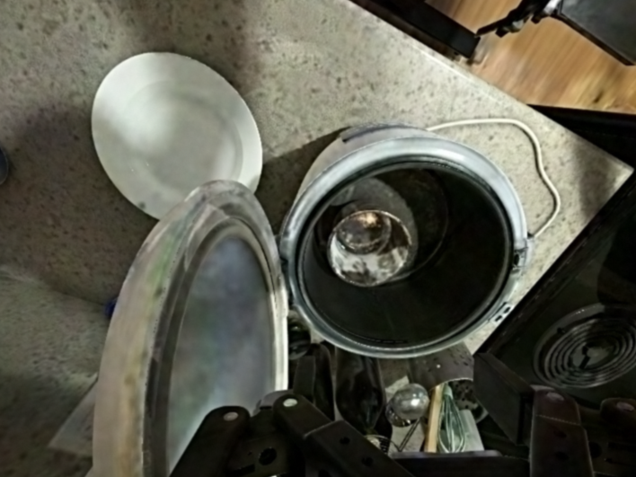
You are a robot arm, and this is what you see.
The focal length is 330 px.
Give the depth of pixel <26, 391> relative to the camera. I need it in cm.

45.1

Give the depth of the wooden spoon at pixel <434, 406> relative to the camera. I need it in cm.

47.7

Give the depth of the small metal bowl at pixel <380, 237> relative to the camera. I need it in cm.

48.8

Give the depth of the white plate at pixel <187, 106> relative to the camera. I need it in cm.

49.3

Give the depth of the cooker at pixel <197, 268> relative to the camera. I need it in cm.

16.9

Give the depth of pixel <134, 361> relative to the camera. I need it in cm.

11.4

